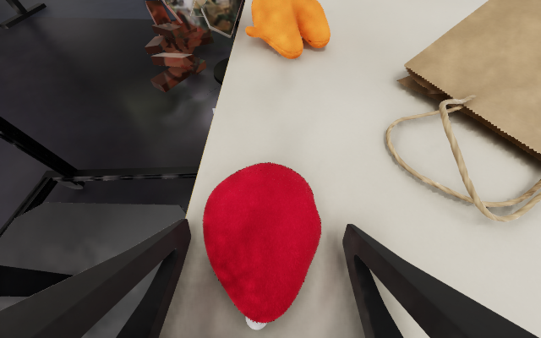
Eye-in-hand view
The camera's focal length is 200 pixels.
How far forward until the jaws are level with the orange plush toy at (290, 25)?
a. 19.0 centimeters
b. 34.7 centimeters
a.
What is the forward (approach-axis) distance from the jaw tips to the brown paper bag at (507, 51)?
a. 11.9 centimeters
b. 24.4 centimeters
c. 5.8 centimeters
d. 2.9 centimeters
a.
Identify the one nearer the gripper fingertips: the spot at (330, 79) or the spot at (524, 7).
a. the spot at (330, 79)
b. the spot at (524, 7)
a.
Compute the distance between the fingertips and the spot at (528, 243).
a. 16.0 centimeters
b. 24.0 centimeters
c. 54.1 centimeters
d. 36.0 centimeters
a.
Sideways and up-down adjustment to point the claw at the brown paper bag?
a. 19.9 centimeters to the right / 8.8 centimeters up
b. 19.9 centimeters to the right / 8.8 centimeters down
c. 19.9 centimeters to the left / 8.8 centimeters up
d. 19.9 centimeters to the left / 8.8 centimeters down
a.
To center the orange plush toy at (290, 25) on the gripper's axis, what sideways and vertical motion is required?
a. 2.0 centimeters to the left / 11.6 centimeters up
b. 2.0 centimeters to the right / 11.6 centimeters up
c. 2.0 centimeters to the right / 11.6 centimeters down
d. 2.0 centimeters to the left / 11.6 centimeters down
b.
